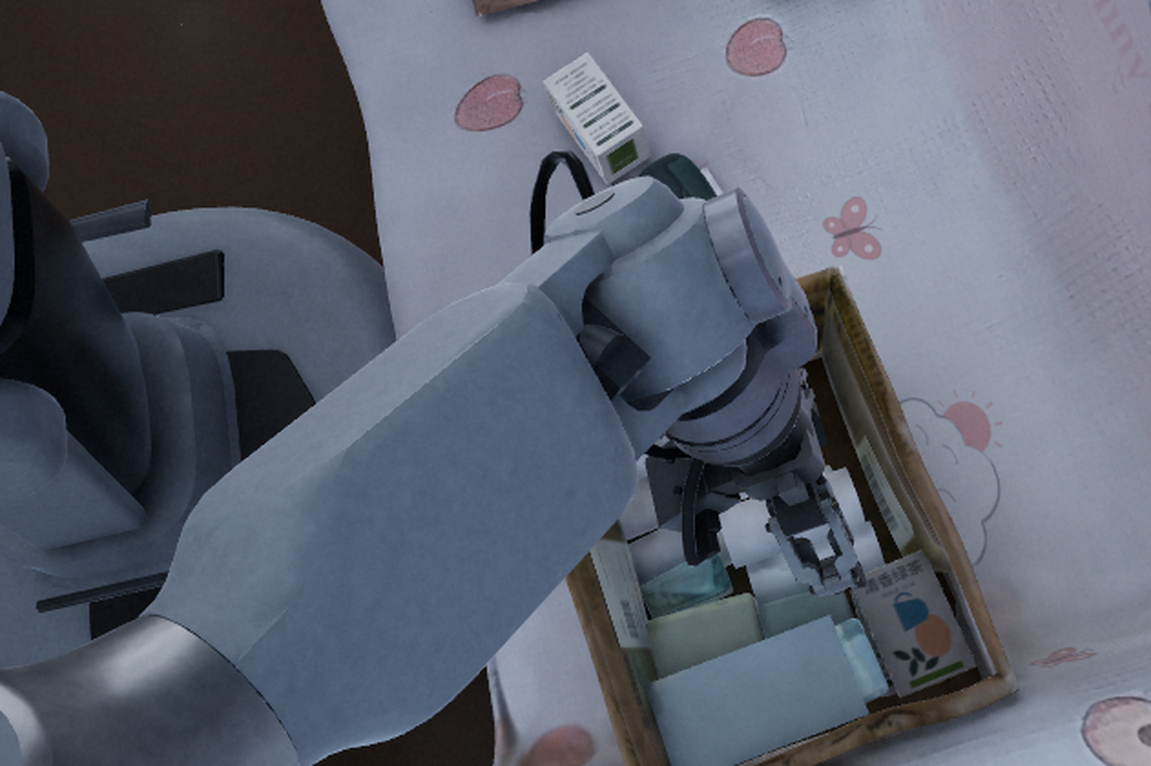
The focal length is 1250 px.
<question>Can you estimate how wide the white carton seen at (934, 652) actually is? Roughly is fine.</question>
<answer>Approximately 2 in.</answer>
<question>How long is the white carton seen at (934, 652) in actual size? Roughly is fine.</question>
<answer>Approximately 3 in.</answer>
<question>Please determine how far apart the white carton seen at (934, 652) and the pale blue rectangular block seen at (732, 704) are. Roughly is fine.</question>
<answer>Approximately 6 in.</answer>
